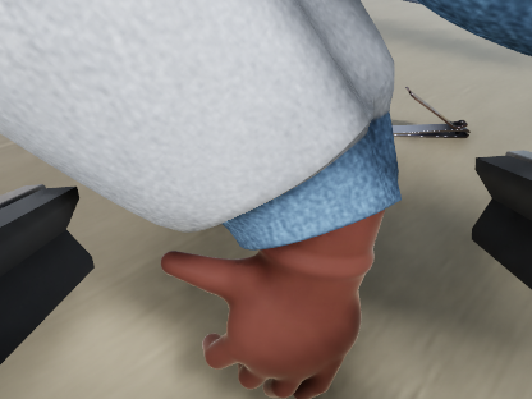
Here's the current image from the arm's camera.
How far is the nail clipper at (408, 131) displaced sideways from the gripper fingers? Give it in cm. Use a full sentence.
To line the gripper up with the nail clipper at (408, 131), it needs to move 8.9 centimetres to the right.

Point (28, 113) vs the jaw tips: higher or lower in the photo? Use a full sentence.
In the photo, point (28, 113) appears higher than the jaw tips.

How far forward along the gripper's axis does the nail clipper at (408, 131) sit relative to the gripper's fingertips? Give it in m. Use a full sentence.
The gripper's remaining advance to be level with the nail clipper at (408, 131) is 0.203 metres.

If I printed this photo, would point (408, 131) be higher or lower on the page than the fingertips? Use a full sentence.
Point (408, 131) is higher in the photo.

